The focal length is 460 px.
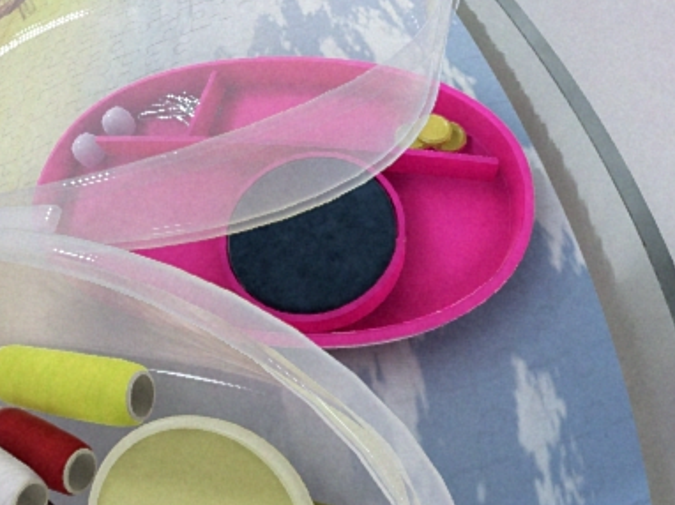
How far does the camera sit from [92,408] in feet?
0.275

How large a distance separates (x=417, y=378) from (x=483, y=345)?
16 millimetres

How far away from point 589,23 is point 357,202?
0.086m

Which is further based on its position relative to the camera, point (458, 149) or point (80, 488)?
point (458, 149)

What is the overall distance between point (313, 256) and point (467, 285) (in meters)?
0.035

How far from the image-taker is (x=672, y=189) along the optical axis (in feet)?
0.303

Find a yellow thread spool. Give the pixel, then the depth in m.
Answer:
[83, 375], 0.086 m

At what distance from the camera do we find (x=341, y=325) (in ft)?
0.324

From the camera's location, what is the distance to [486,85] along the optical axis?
12.4 centimetres

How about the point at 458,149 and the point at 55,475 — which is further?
the point at 458,149

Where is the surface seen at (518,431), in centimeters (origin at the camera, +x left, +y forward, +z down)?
(-3.9, 8.7, 3.8)

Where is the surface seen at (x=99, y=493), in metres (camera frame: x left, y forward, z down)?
(0.046, 0.073, 0.048)

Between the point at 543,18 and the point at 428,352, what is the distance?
0.115 m

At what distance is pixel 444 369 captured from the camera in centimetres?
9.5

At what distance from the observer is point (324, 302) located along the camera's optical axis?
0.302 ft

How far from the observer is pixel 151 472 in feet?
0.245

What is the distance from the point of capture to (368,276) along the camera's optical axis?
9.3cm

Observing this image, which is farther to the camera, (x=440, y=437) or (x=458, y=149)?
(x=458, y=149)
